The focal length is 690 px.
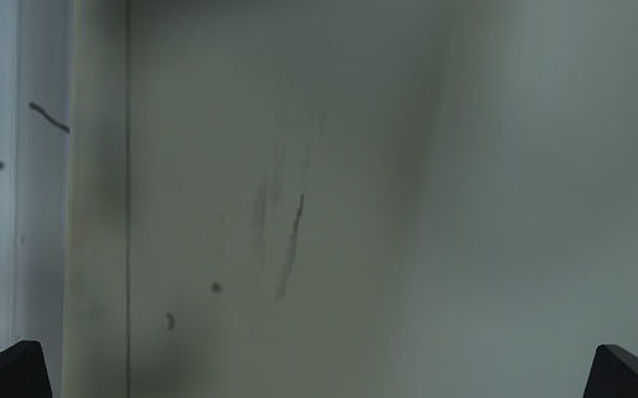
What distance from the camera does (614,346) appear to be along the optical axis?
10.7 centimetres

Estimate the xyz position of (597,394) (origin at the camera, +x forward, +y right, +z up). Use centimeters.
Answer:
(10.9, 4.3, -3.0)

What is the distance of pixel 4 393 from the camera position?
0.323 feet

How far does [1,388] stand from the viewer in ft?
0.32

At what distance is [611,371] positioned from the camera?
10.4 cm

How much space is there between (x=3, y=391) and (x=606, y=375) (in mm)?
89

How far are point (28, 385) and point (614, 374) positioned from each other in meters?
0.09

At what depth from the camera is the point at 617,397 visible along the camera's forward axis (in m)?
0.10

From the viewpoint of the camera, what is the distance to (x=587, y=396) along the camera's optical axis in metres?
0.11

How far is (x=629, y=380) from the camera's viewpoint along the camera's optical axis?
9.8 centimetres

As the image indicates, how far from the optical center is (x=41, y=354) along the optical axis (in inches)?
4.39

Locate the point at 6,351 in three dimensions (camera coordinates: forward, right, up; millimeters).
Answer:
(104, -48, -23)

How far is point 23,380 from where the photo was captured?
0.344 ft

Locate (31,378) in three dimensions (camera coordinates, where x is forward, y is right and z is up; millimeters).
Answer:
(108, -45, -28)
